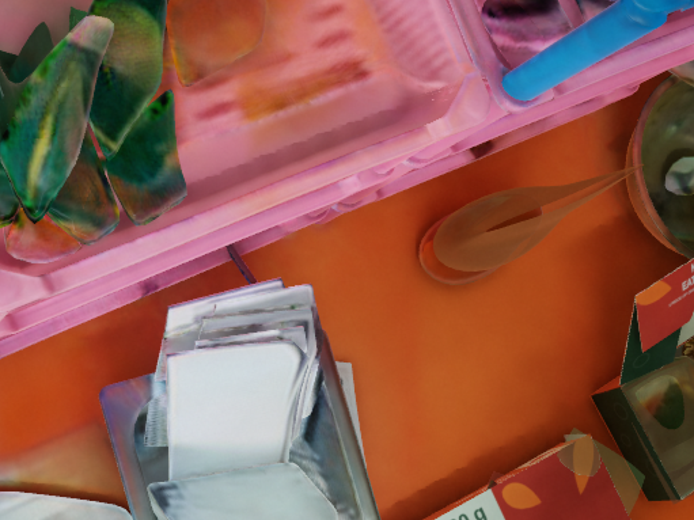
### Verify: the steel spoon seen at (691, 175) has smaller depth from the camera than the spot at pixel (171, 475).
nope

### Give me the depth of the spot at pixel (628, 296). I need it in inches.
Depth: 44.9in.

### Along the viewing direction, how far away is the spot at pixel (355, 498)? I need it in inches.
36.0in, roughly.

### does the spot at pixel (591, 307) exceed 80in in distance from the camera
nope

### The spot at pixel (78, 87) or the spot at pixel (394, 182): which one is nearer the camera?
The nearer one is the spot at pixel (78, 87).

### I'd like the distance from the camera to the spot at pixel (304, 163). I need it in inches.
Approximately 28.3in.

